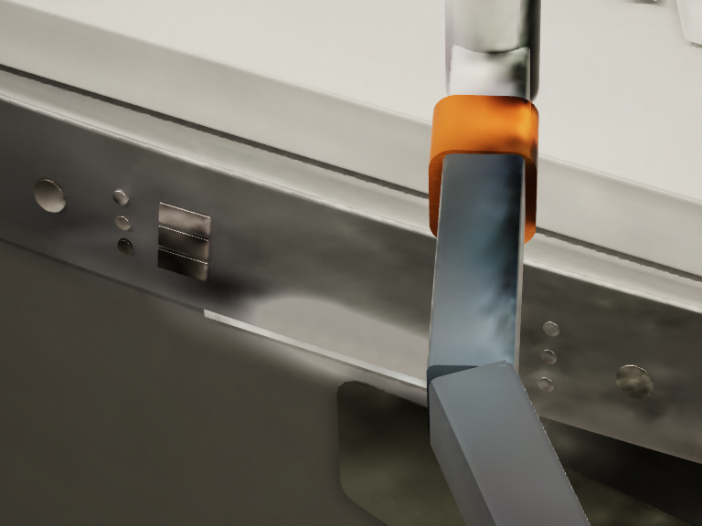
Find the depth of the surface at (x=356, y=205). A rough figure will do.
=> 4 feet
Give the depth of the surface at (x=496, y=286) relative to the camera. A rough figure will do.
=> 2 feet
So which is further, the surface at (x=53, y=376) or the surface at (x=672, y=52)?
=> The surface at (x=53, y=376)
Along the viewing direction, how far away is the surface at (x=637, y=200)? A rough figure will do.
=> 4 feet
how far apart the surface at (x=356, y=205) and the surface at (x=496, y=286)
A rough figure will do.
=> 2 feet
Tell me how far into the scene the surface at (x=365, y=53) sits, measured from the camera. A rough figure will do.
=> 4 feet
